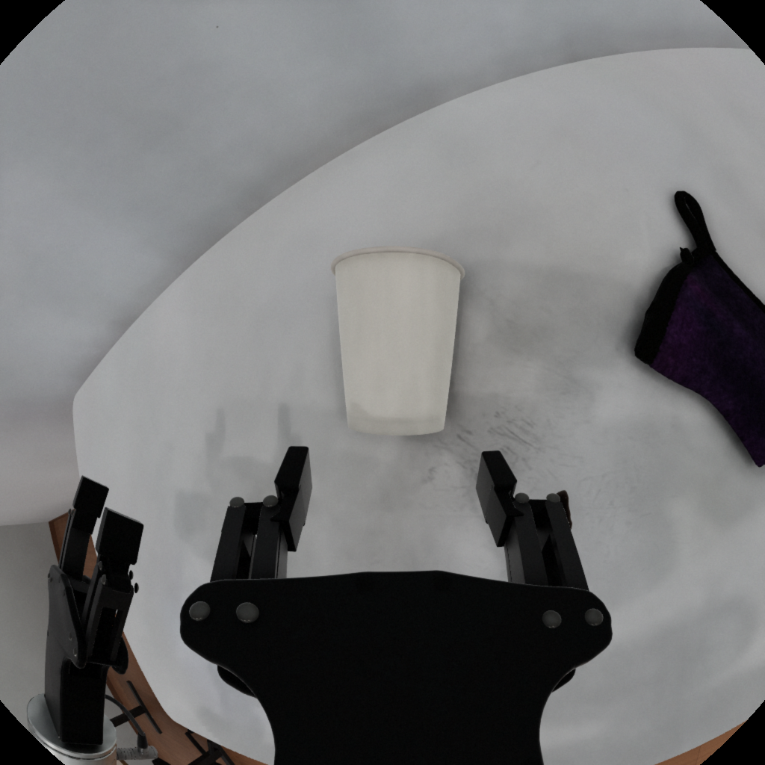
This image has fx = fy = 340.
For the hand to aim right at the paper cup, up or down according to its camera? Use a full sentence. For the fingers to point right at the paper cup, the wrist-cam view says move up.
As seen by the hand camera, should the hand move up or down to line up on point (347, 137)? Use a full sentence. To face point (347, 137) head-on, the arm should shift in its camera frame up.
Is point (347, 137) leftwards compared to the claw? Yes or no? yes
